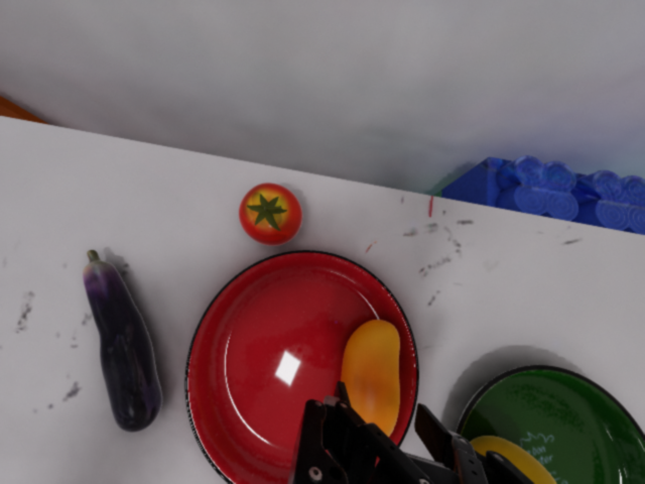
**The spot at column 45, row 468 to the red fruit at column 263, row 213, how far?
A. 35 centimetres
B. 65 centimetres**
A

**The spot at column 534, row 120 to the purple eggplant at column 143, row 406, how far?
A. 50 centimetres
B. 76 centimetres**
B

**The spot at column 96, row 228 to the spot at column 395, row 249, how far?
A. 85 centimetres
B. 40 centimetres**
B

